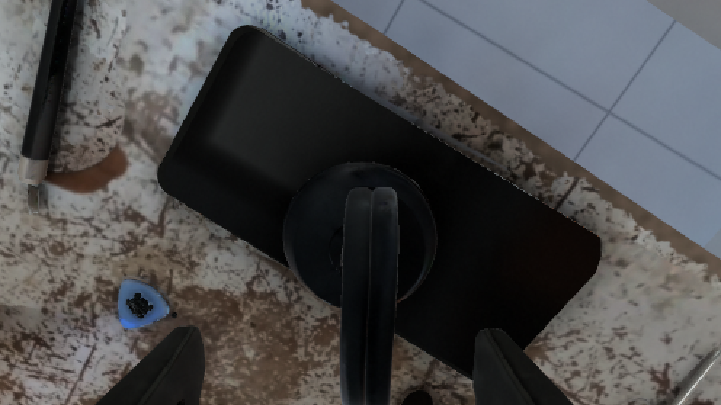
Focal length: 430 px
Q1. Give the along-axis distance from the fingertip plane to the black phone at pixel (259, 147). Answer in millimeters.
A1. 72

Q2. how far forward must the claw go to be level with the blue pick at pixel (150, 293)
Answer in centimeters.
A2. 6.5

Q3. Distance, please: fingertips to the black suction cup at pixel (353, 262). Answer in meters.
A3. 0.020

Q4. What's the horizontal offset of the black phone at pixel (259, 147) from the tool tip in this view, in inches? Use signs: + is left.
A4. 1.1

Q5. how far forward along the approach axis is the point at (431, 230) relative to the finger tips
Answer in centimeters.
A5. 5.3

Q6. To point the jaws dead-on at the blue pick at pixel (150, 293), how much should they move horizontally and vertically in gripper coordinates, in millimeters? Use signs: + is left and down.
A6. [80, 54]

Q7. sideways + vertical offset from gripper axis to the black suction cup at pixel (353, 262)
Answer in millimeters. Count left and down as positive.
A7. [-3, -18]

